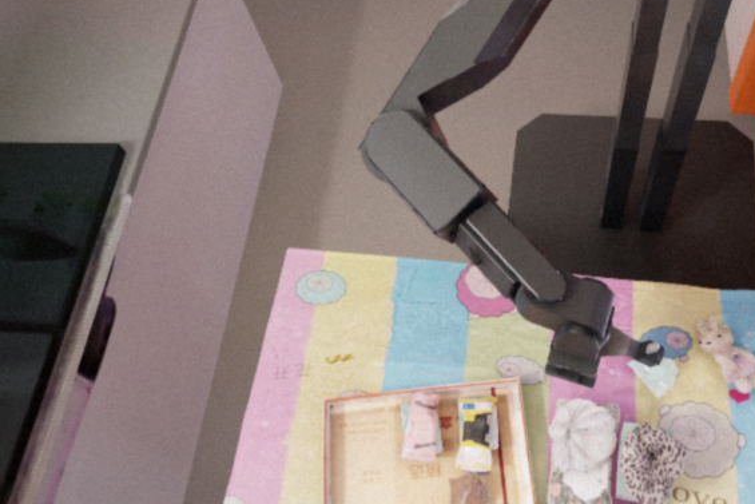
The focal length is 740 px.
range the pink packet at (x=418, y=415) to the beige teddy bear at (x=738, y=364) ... 47.9 centimetres
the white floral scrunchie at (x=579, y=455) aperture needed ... 9.1 centimetres
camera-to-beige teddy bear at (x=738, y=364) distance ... 108.9 centimetres
